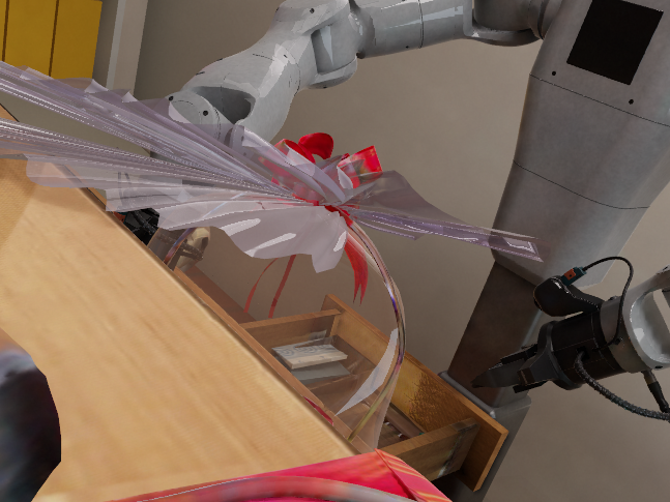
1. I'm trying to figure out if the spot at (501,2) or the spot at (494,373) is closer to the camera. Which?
The spot at (494,373).
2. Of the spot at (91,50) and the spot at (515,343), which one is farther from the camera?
The spot at (91,50).
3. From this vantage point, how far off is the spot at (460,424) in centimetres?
100.5cm.
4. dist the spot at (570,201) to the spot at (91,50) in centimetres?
190.2cm.
